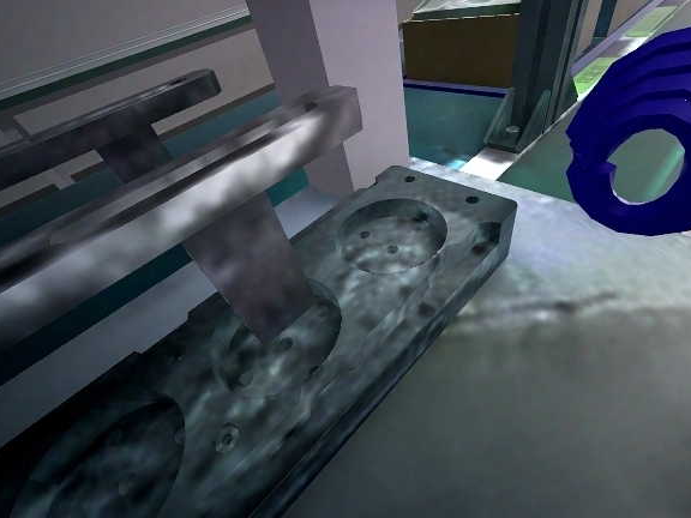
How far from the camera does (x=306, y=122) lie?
5.3cm

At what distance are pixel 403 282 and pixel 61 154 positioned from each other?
9.5 cm

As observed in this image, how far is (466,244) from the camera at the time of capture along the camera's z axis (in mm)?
96

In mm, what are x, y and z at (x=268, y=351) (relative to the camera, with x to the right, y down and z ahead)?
(-22, 26, 91)

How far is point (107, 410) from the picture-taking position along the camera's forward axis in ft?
0.274

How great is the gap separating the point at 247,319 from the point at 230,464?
29 mm

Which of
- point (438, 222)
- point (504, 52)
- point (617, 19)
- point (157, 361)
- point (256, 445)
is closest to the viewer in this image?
point (256, 445)

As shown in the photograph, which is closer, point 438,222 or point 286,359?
point 286,359

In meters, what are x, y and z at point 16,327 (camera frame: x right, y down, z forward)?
(-0.038, 0.008, 0.039)

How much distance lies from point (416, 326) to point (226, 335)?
55 mm

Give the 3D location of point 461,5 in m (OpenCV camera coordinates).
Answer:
(0.127, -0.277, 0.342)

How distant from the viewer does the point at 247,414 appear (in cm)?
7.1

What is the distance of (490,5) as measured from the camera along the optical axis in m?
0.321

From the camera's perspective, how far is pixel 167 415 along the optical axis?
3.32 inches

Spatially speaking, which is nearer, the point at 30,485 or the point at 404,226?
the point at 30,485

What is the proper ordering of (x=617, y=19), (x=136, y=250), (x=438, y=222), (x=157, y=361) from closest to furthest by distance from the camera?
1. (x=136, y=250)
2. (x=157, y=361)
3. (x=438, y=222)
4. (x=617, y=19)

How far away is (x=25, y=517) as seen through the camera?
0.070 meters

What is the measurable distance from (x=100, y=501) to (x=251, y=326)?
5.4cm

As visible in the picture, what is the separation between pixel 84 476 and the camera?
7.8 centimetres

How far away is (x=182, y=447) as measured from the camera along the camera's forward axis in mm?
77

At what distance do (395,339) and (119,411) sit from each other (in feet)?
0.245

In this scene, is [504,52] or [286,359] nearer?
[286,359]

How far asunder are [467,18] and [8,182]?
1.308 ft
